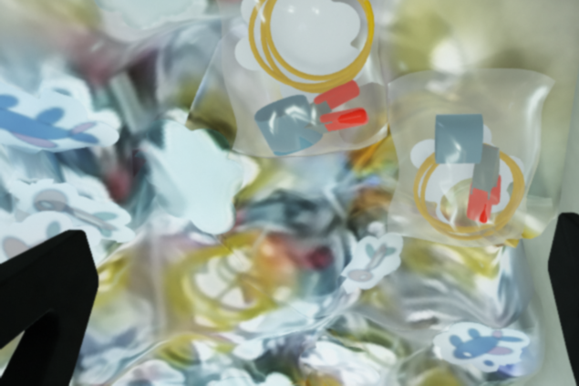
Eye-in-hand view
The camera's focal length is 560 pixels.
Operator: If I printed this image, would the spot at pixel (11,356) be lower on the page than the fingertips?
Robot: Yes.
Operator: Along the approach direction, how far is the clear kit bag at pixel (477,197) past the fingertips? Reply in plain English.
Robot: The gripper's remaining advance to be level with the clear kit bag at pixel (477,197) is 0.099 m.
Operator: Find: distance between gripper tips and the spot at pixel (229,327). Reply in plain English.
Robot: The spot at pixel (229,327) sits 0.190 m from the gripper's fingertips.
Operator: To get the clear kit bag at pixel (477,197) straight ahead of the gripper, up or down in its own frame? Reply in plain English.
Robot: To aim directly at the clear kit bag at pixel (477,197), the end effector must shift, in its own frame, down.
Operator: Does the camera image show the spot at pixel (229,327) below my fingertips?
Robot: Yes.
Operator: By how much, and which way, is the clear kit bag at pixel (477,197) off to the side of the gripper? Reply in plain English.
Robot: The horizontal offset in the image from the tool tip to the clear kit bag at pixel (477,197) is 0.056 m right.
